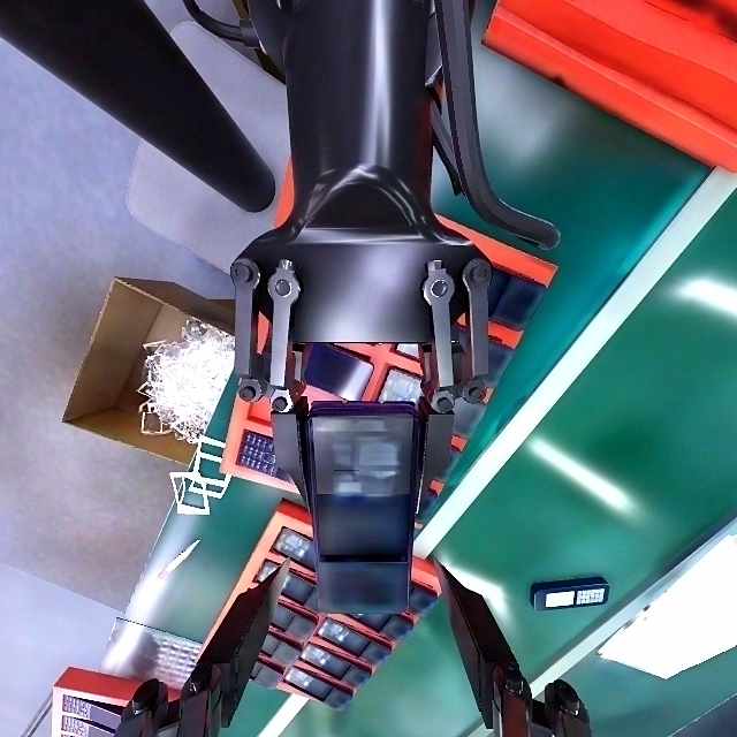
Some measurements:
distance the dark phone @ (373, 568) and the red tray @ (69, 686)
0.81 m
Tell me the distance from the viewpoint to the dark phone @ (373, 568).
0.13 m
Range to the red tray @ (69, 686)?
0.46 m
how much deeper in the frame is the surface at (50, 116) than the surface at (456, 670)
0.32 m
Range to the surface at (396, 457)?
0.12 m
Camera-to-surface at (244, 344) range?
0.09 m
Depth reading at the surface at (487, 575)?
0.43 m
